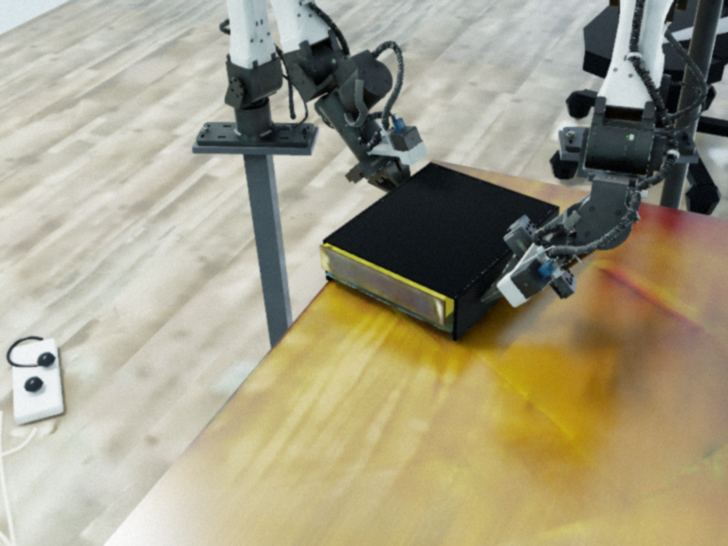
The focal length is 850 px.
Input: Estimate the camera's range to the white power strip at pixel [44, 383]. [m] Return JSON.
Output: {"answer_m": 2.02}
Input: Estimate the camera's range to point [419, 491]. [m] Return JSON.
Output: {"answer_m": 0.87}
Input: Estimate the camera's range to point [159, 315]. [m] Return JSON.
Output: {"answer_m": 2.26}
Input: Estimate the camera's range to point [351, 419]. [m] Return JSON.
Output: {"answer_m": 0.95}
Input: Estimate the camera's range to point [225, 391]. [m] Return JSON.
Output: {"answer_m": 2.02}
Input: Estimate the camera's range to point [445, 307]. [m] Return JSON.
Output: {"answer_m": 1.01}
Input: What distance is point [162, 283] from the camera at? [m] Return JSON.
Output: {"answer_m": 2.37}
